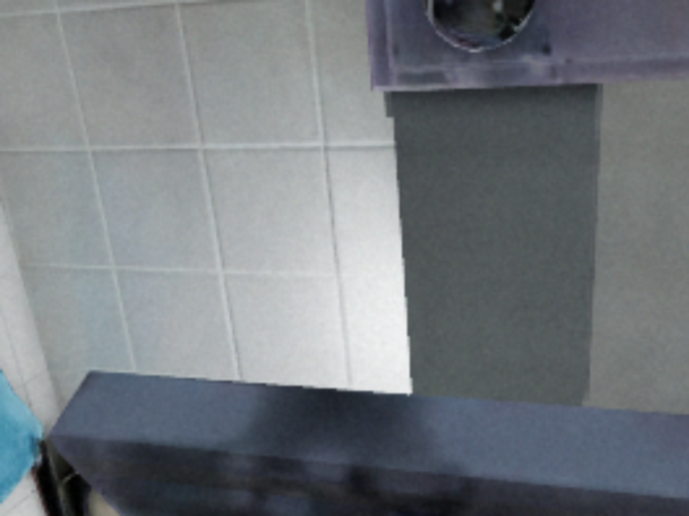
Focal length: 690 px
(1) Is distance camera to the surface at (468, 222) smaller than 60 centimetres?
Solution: yep
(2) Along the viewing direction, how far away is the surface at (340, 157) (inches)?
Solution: 22.6 inches
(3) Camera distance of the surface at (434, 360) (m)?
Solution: 0.275 metres
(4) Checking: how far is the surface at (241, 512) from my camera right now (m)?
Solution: 0.096 metres
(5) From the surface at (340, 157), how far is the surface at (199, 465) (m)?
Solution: 0.490 metres
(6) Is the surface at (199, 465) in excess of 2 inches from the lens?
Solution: yep
